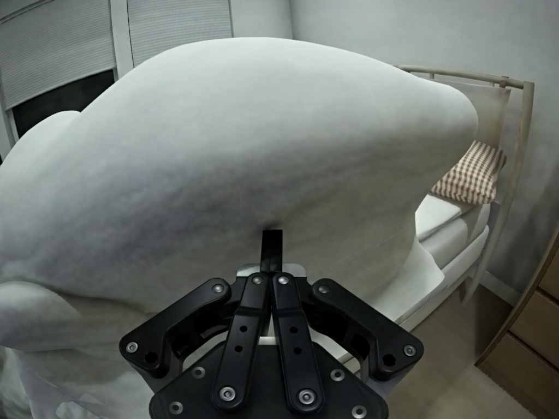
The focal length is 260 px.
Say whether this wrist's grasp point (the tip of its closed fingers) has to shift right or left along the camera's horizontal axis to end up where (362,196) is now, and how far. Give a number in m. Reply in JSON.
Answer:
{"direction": "right", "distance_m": 0.064}

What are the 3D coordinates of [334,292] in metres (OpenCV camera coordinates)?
(0.025, 0.037, 0.111)

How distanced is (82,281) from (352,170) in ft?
0.575

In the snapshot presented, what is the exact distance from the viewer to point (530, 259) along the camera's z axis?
2.872ft

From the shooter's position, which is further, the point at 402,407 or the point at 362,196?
the point at 402,407

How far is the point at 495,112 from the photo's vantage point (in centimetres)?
65.7

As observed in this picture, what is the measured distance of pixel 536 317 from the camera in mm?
520

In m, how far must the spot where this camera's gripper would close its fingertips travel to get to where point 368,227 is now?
0.142

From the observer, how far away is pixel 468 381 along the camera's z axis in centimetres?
73.7

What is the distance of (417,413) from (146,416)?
988mm

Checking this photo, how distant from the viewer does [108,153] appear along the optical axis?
0.268 feet

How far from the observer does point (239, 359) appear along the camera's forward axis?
0.261ft

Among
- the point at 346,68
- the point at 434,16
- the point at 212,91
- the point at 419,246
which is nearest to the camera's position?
the point at 212,91

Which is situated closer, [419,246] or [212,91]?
[212,91]

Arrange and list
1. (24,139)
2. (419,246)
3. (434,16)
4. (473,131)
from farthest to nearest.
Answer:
(434,16) → (419,246) → (473,131) → (24,139)

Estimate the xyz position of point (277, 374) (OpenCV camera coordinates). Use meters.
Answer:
(-0.001, 0.060, 0.081)

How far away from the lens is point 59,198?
0.090 meters

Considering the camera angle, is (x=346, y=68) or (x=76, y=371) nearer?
(x=346, y=68)

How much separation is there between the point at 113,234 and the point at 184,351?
0.062 m

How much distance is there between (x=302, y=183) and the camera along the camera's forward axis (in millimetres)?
112

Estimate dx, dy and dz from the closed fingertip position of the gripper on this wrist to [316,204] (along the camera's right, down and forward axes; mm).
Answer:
(25, -24, -15)

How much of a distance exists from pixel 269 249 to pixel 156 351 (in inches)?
3.14

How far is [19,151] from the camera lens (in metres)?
0.121

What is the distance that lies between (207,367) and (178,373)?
2.2cm

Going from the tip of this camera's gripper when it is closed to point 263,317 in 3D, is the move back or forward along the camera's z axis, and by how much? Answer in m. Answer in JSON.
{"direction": "back", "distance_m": 0.061}

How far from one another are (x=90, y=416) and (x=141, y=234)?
40.6 cm

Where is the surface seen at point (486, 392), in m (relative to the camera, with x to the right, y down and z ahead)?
(0.881, 0.779, 0.655)
